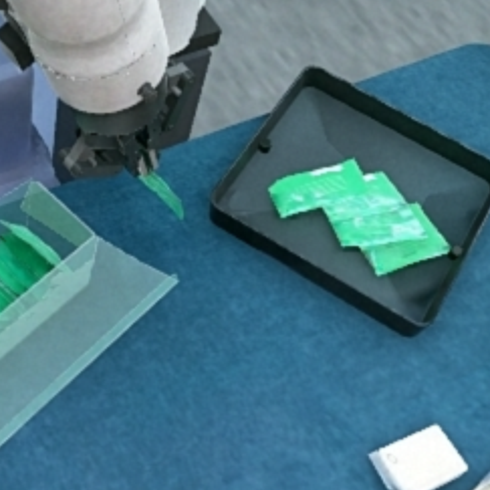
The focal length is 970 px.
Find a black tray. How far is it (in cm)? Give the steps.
Position in the image: (446, 172)
Opposite edges: (252, 135), (465, 258)
Size in pixels = sqrt((465 - 252)^2 + (258 - 135)^2) = 246 px
Real size ≈ 27.9 cm
Depth = focal length * real size / size in pixels = 970 * 27.9 / 246 = 110.0 cm
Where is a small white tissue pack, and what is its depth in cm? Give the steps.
Position in the image: (402, 476)
Opposite edges: (406, 437), (432, 489)
Size in pixels = sqrt((432 - 406)^2 + (489 - 437)^2) = 58 px
Real size ≈ 5.5 cm
Depth = focal length * real size / size in pixels = 970 * 5.5 / 58 = 92.0 cm
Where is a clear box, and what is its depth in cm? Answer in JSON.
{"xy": [83, 291], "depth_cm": 90.9}
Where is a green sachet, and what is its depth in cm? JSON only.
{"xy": [380, 257], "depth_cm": 108.5}
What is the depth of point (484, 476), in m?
0.967
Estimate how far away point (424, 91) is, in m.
1.251
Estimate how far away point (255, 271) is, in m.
1.069
